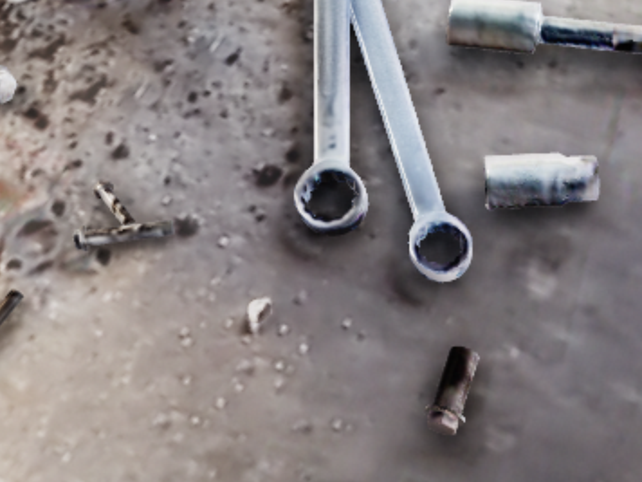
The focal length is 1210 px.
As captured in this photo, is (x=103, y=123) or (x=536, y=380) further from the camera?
(x=103, y=123)

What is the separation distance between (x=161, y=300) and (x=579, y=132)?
178 mm

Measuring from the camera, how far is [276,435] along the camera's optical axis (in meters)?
0.44

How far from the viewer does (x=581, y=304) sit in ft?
1.47

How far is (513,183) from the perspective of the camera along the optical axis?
0.45 m

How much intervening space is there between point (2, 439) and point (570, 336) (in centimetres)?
21.2

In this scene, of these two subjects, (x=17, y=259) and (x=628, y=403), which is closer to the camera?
(x=628, y=403)

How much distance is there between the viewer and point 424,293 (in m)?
0.46

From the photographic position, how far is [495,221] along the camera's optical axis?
467mm

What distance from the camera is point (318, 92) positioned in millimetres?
491

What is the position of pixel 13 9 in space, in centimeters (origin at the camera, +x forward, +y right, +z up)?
(54.2, -13.6, 10.2)

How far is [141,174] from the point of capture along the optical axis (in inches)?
19.49

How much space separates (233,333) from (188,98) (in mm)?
110

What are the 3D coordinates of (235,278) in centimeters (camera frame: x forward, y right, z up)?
(46.8, -3.3, -1.5)

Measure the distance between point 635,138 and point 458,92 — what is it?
0.242 ft

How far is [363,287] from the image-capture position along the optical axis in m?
0.46

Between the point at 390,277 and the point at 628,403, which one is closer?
the point at 628,403
